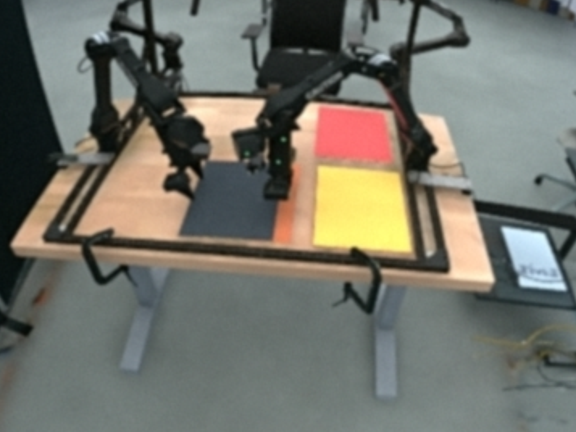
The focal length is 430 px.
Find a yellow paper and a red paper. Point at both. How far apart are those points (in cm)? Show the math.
Yellow paper: pixel (365, 221), depth ≈ 104.0 cm
Red paper: pixel (341, 132), depth ≈ 129.2 cm
Offset across the image ≈ 31.8 cm
Depth offset = 129.2 − 104.0 = 25.2 cm
Distance = √(offset across the image² + depth offset²) = √(31.8² + 25.2²) = 40.6 cm
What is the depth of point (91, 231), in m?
0.956
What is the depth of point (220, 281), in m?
1.882
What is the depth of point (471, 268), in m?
0.978
